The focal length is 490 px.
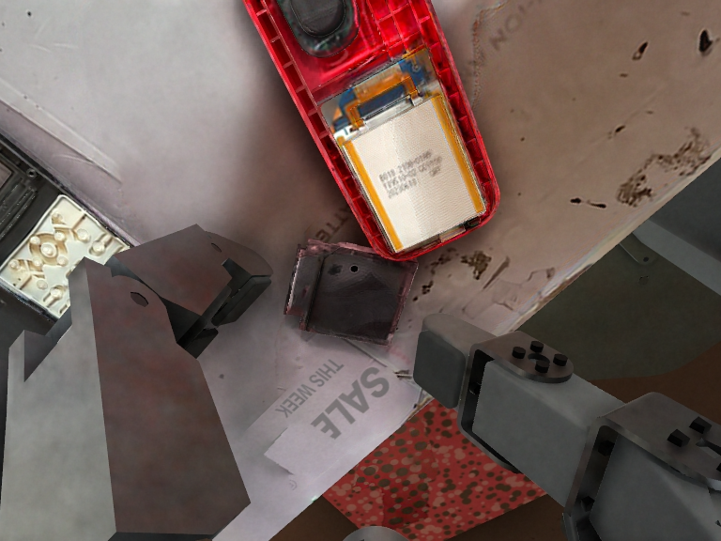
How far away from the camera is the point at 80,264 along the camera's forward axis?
8.5cm

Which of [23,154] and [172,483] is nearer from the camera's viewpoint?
[172,483]

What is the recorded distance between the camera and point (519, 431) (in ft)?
0.491

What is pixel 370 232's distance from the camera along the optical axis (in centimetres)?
17.2

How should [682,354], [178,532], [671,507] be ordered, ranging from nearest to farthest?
[178,532]
[671,507]
[682,354]

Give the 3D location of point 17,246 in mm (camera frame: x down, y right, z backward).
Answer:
(-9, -123, -167)

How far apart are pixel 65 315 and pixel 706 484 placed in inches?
5.43

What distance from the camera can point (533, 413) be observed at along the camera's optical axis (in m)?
0.144

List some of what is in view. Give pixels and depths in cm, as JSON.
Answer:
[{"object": "open red mobile phone", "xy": [370, 64], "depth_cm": 15.2}, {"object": "black rectangular slab", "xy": [365, 292], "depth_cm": 18.6}]

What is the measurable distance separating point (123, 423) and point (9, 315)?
0.156m

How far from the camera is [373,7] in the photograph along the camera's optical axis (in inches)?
5.71

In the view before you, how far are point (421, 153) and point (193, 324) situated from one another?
0.297ft

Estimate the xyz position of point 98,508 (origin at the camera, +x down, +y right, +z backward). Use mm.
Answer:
(27, -30, -54)

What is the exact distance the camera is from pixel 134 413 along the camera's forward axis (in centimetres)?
6.6

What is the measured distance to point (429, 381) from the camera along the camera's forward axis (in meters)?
0.177

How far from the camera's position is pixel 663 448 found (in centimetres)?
11.6
